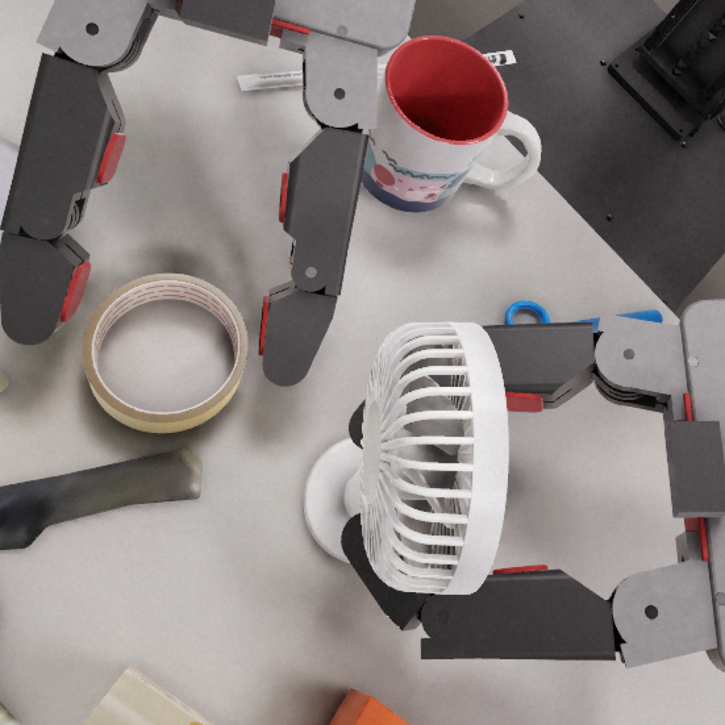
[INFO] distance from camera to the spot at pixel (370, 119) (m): 0.401
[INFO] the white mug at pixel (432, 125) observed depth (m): 0.556
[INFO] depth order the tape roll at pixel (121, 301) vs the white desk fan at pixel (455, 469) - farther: tape roll
